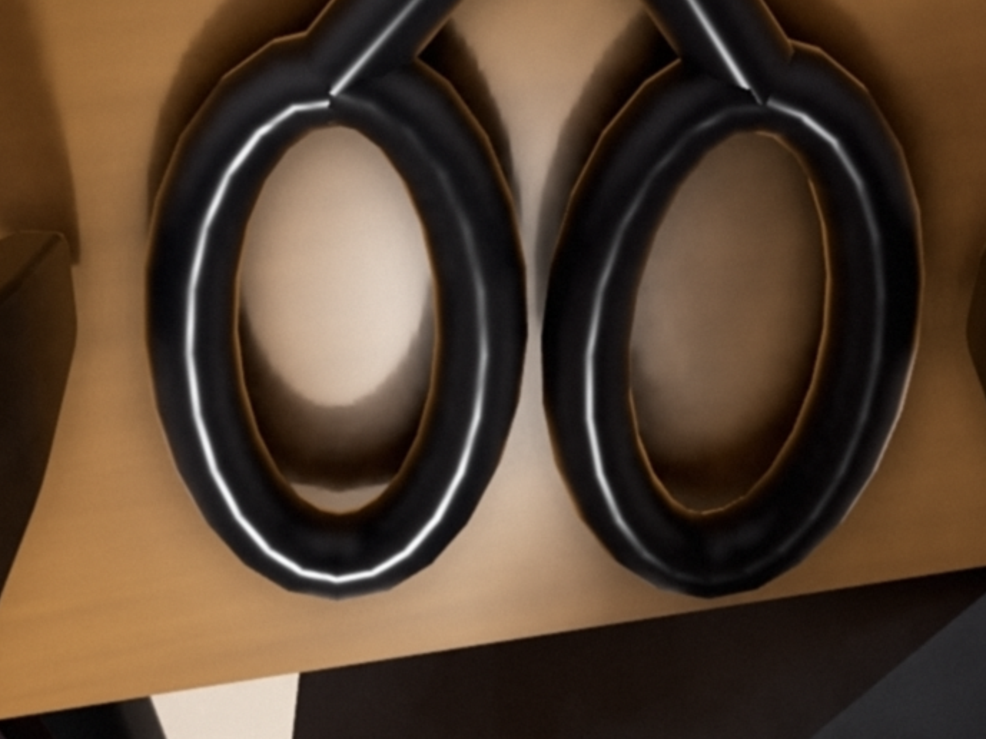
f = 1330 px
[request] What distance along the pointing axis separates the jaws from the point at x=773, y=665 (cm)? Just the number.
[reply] 1.9
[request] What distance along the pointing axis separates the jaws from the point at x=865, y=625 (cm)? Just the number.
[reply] 1.4
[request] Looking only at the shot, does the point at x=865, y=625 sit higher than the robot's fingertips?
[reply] no
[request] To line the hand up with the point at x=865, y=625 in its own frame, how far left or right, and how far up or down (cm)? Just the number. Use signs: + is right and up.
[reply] [4.1, -5.2]
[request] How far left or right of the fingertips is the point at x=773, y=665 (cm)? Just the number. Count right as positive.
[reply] 3.3
